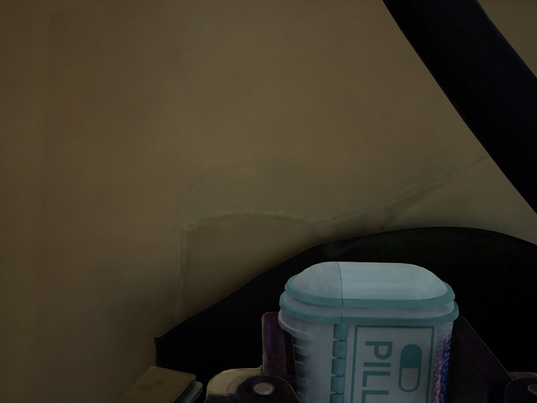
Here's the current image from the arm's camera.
Operator: please estimate depth for the point at (312,181)
(in centimeters) Number only.
Robot: 27.8
Operator: please estimate depth for the point at (105,62)
(in centimeters) Number only.
Robot: 26.6
Operator: please estimate depth for the point at (188,2)
(in centimeters) Number only.
Robot: 26.1
